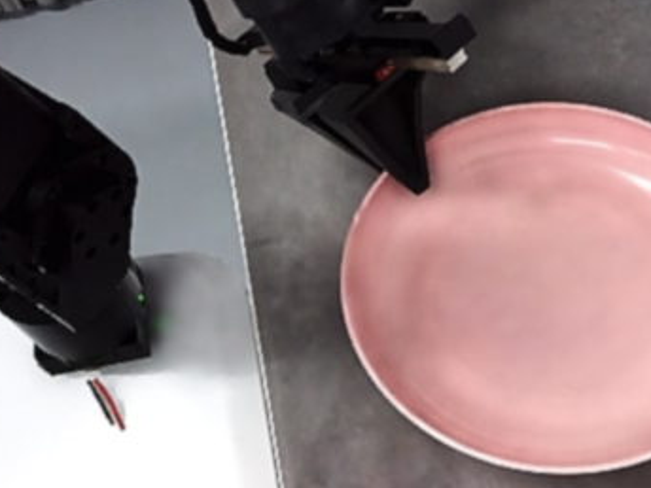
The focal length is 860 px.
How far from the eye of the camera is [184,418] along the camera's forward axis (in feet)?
1.43

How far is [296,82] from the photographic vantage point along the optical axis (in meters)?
0.42

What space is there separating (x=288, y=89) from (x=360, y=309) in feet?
0.37

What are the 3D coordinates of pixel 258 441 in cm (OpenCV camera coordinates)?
(-3.4, 10.1, 42.9)

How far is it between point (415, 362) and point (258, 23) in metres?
0.17

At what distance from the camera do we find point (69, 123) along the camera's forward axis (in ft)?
1.08

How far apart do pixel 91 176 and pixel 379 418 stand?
184 mm

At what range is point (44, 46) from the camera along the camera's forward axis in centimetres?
159.3

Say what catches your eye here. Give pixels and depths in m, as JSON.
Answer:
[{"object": "pink plate", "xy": [595, 305], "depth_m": 0.414}]

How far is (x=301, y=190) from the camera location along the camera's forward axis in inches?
19.54

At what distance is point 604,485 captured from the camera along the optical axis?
399 mm

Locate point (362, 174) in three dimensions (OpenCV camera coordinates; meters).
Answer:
(0.021, -0.038, 0.496)

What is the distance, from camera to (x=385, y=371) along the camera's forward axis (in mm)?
399

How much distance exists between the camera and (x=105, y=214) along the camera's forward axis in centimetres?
35.6
